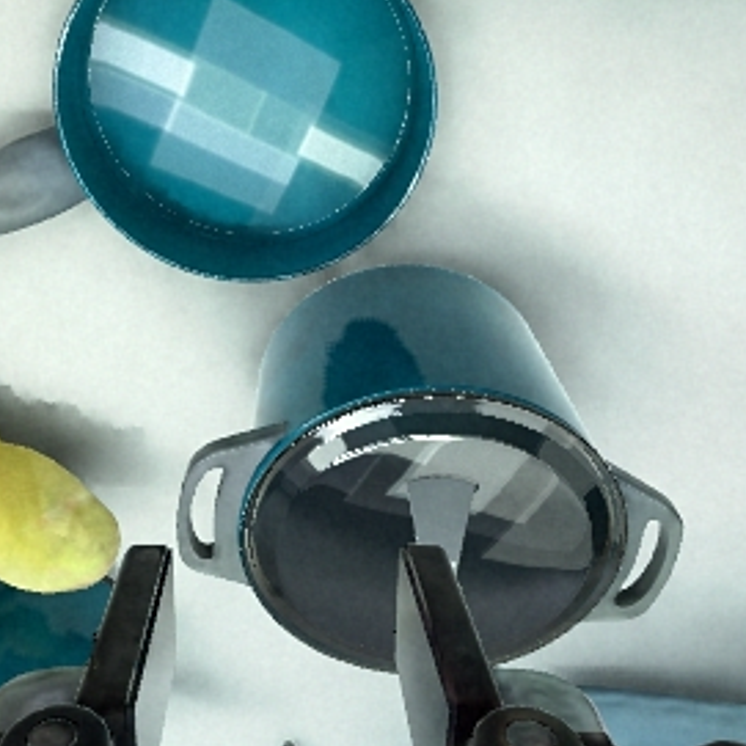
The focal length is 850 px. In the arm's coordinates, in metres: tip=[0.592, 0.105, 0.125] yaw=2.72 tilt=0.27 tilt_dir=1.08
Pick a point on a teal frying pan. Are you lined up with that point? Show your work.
Teal frying pan: pixel (246, 50)
Where the gripper would land: (289, 187)
Error right in the picture ≈ -0.014 m
Error up in the picture ≈ 0.046 m
Picture right, in the arm's axes = (cos(yaw), sin(yaw)) = (cos(2.72), sin(2.72)) = (-0.912, 0.409)
Picture up, in the arm's axes = (-sin(yaw), cos(yaw)) = (-0.409, -0.912)
Move = error right × picture right + error up × picture up = -0.014 × (-0.912, 0.409) + 0.046 × (-0.409, -0.912) = (-0.006, -0.048) m
New position = tip + move = (0.592, 0.105) + (-0.006, -0.048) = (0.586, 0.057) m
Length of the move = √((-0.006)² + (-0.048)²) = 0.048 m
Lined up (within 0.02 m)? 0.048 ≥ 0.02, so no
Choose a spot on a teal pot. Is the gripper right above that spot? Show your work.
Teal pot: pixel (339, 350)
Where the gripper would land: (289, 187)
Error right in the picture ≈ 0.016 m
Error up in the picture ≈ -0.032 m
Picture right, in the arm's axes = (cos(yaw), sin(yaw)) = (cos(2.72), sin(2.72)) = (-0.912, 0.409)
Picture up, in the arm's axes = (-sin(yaw), cos(yaw)) = (-0.409, -0.912)
Move = error right × picture right + error up × picture up = 0.016 × (-0.912, 0.409) + (-0.032) × (-0.409, -0.912) = (-0.002, 0.036) m
New position = tip + move = (0.592, 0.105) + (-0.002, 0.036) = (0.590, 0.141) m
Length of the move = √((-0.002)² + 0.036²) = 0.036 m
Lined up (within 0.02 m)? 0.036 ≥ 0.02, so no
